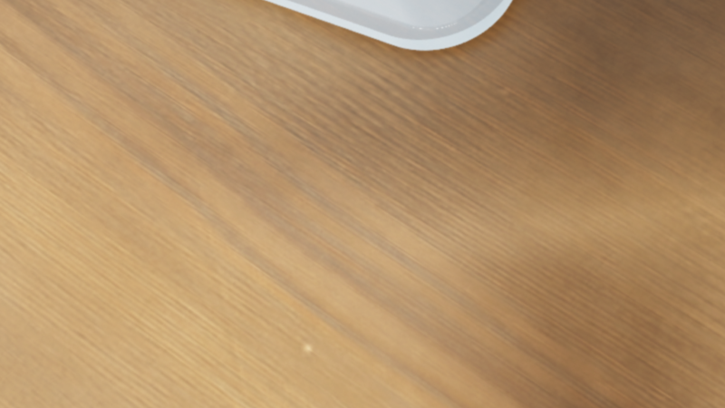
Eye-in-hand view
Less than 8.1 inches from the camera: is that where the spot at 185,307 is?
No.
Judge whether the spot at 526,12 lies more than 7 inches away from the camera.
Yes.
Say the depth of the spot at 497,394.
~11.0 inches.
what depth is the spot at 432,183 at
~11.7 inches.
If I drew a straight line from the spot at 432,183 to the spot at 489,306, how long would it be?
~1.2 inches.
Give me the range from the camera to the spot at 489,306.
~11.2 inches.
I want to know how far the spot at 184,97 is from the camera.
~12.5 inches.
How far does the spot at 437,168 lie from the point of view of this shot?
~11.8 inches.
